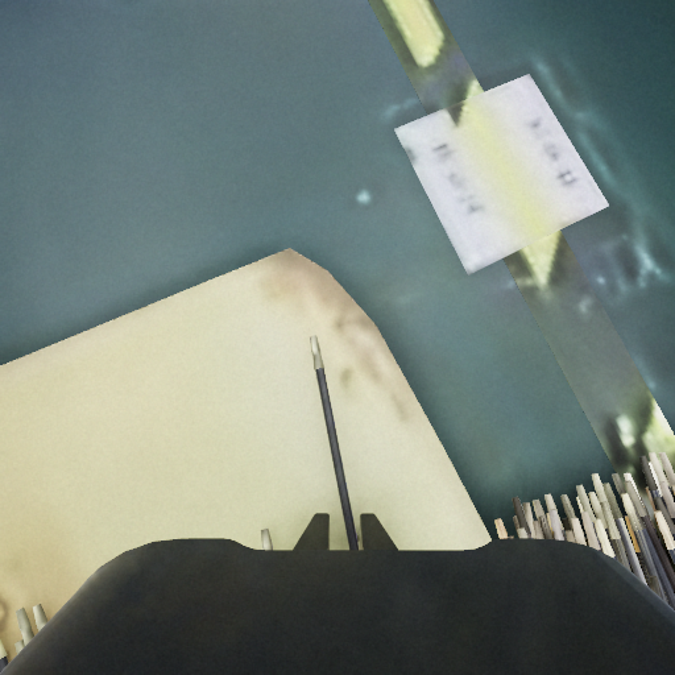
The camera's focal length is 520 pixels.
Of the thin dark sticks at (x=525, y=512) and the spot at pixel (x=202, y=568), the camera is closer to the spot at pixel (x=202, y=568).
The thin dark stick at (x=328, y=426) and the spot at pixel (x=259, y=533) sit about 3.6 cm from each other.
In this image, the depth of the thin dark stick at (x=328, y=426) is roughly 15.6 cm.
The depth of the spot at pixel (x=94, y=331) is 16.0 cm.
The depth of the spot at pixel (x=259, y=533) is 15.0 cm.
